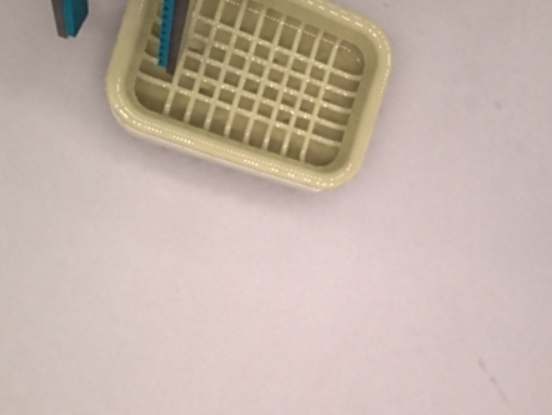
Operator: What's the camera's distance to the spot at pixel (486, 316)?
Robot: 300mm from the camera.
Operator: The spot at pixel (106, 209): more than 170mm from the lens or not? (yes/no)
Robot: yes
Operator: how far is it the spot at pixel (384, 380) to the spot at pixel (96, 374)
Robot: Best guess: 156mm.
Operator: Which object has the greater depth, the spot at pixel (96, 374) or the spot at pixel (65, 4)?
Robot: The spot at pixel (96, 374), I'd say.
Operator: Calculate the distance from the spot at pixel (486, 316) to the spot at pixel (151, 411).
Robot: Around 199mm, point to point.
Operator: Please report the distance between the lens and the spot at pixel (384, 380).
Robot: 289mm from the camera.
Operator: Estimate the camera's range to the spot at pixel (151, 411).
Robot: Its depth is about 265mm.
